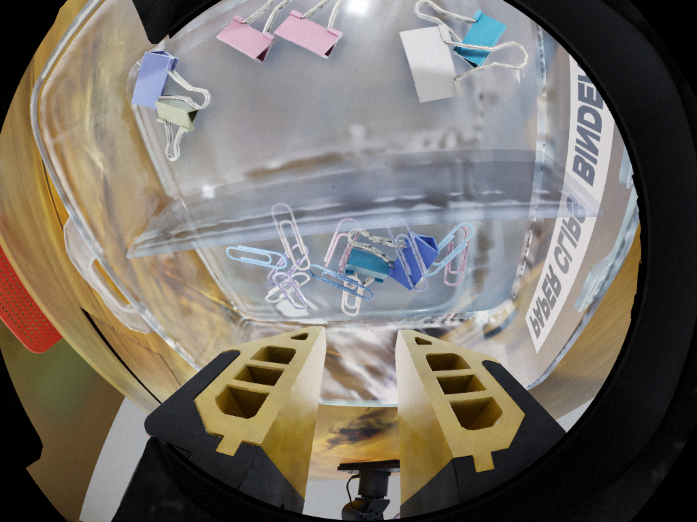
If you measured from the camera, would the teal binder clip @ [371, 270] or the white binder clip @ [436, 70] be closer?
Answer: The white binder clip.
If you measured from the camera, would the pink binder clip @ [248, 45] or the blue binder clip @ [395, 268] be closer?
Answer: The pink binder clip.
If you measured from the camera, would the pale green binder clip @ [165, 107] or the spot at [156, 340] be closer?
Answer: The pale green binder clip @ [165, 107].
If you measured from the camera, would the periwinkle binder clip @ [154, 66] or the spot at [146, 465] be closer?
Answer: The spot at [146, 465].
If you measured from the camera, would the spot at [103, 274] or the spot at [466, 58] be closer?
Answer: The spot at [466, 58].
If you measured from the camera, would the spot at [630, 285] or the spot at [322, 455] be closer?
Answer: The spot at [630, 285].
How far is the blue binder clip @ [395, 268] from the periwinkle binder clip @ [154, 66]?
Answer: 0.110 metres.
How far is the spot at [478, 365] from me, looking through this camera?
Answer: 0.063 metres.
